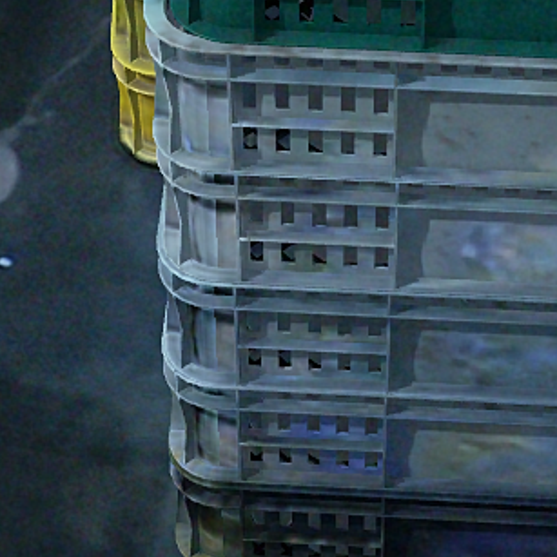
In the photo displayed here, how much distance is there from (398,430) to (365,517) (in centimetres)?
14.2

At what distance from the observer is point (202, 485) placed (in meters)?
2.592

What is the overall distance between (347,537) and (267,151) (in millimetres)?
495

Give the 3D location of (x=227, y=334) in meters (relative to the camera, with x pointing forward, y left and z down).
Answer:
(2.460, 0.043, 0.047)

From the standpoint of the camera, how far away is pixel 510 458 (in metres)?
2.553

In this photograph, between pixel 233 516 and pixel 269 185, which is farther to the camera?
pixel 233 516

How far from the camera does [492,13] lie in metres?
2.172

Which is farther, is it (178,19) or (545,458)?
(545,458)

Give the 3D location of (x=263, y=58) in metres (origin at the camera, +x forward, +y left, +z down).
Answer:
(2.216, 0.011, -0.167)

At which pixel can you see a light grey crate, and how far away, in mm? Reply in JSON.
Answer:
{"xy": [209, 322], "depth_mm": 2450}

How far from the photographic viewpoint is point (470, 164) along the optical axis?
89.98 inches

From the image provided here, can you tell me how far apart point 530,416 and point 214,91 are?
1.478 feet

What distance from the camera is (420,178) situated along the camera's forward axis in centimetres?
228.3

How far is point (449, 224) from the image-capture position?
2.338 m

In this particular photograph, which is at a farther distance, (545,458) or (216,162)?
(545,458)

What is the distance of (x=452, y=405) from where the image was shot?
8.215ft

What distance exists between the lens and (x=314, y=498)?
2612 millimetres

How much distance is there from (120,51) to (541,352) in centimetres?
70.3
